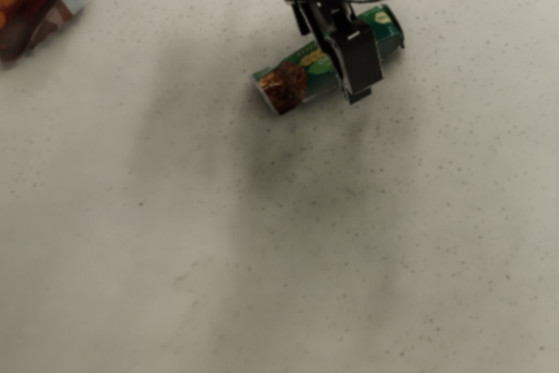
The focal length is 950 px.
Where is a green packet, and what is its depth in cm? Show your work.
Position in the image: (299, 83)
Edge pixels: (284, 58), (307, 101)
Apparent span = √((307 - 284)² + (101 - 58)²) = 49 px
Actual span ≈ 4.1 cm
Depth = focal length × actual span / apparent span = 950 × 4.1 / 49 = 79.5 cm
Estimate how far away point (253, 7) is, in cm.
84.5
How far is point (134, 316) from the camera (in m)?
0.712
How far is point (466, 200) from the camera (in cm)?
72.2
